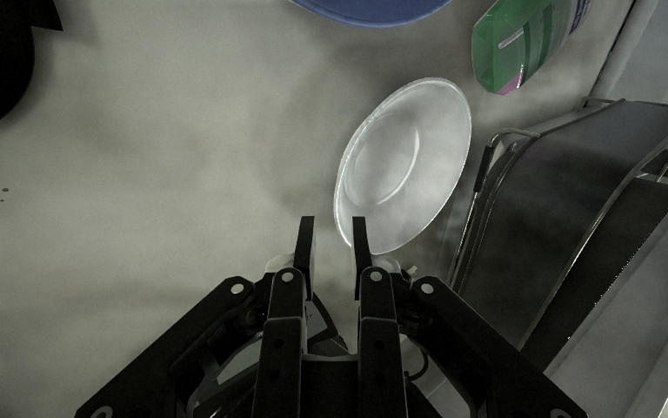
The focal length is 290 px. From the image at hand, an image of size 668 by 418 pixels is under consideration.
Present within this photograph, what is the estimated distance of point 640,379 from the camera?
441mm

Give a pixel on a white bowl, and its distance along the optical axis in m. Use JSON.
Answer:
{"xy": [407, 147], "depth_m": 0.244}

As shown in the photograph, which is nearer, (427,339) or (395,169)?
(427,339)

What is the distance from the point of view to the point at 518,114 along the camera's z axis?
1.101 ft

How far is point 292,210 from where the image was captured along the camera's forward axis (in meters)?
0.208

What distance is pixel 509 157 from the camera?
0.882 feet

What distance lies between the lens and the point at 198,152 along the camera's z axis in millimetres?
152

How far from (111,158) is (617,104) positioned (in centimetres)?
53.3

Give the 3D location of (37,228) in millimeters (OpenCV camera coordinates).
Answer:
(-132, 9, 128)

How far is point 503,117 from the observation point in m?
0.319

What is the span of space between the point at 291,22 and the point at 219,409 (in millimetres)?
239

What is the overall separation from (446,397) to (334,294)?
293mm

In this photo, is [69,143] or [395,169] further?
[395,169]

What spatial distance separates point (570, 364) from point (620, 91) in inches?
31.15

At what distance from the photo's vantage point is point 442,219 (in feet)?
1.146

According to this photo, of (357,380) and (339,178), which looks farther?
(339,178)

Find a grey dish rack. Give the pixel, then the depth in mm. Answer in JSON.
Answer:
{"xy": [543, 186], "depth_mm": 235}

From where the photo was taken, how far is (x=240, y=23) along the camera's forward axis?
136mm

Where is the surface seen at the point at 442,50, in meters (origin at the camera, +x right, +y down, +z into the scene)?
(0.082, -0.120, 0.218)
